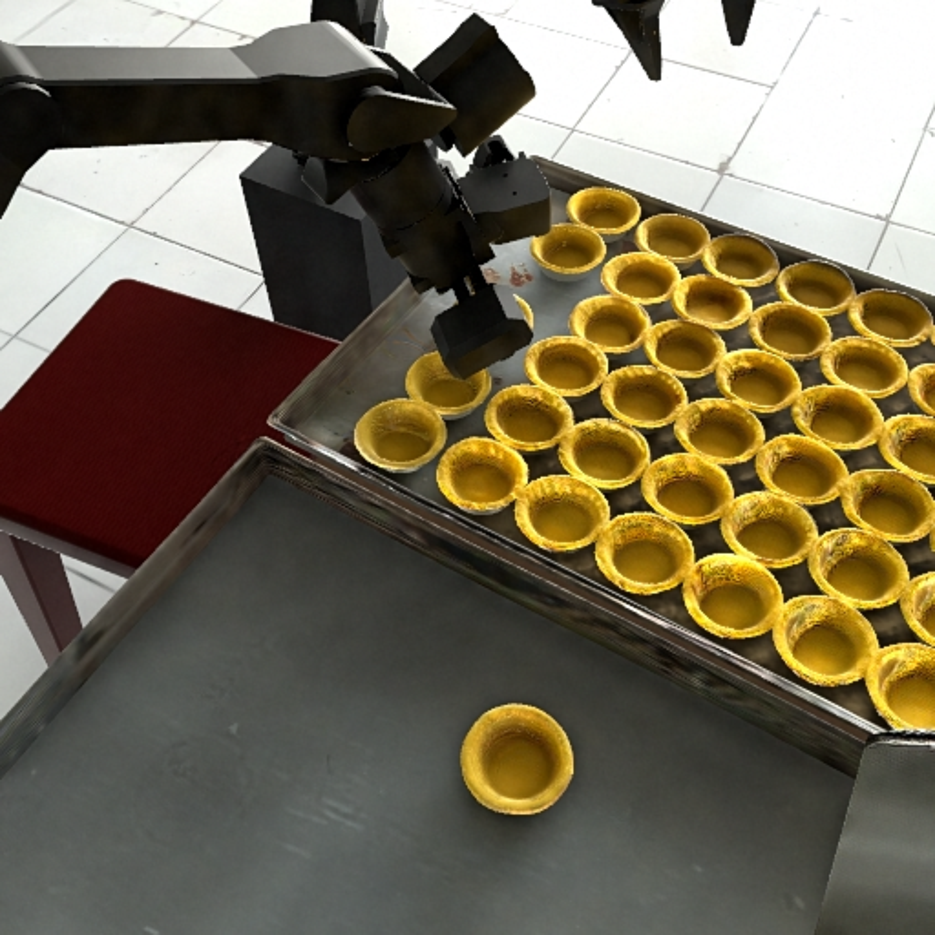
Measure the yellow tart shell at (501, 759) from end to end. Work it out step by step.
True span ~ 6.6 cm
Opposite edges: (460, 759), (572, 759)
Span in the image = 572 - 460 = 112 px
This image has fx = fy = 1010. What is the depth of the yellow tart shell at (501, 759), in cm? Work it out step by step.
Distance from the camera = focal length * true span / span in the image = 1010 * 6.6 / 112 = 59.5 cm
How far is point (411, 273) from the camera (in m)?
0.701
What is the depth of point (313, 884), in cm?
56.9
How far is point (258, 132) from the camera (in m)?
0.545
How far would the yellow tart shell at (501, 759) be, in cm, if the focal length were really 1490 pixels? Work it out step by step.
Distance from the camera = focal length * true span / span in the image = 1490 * 6.6 / 112 = 87.8 cm
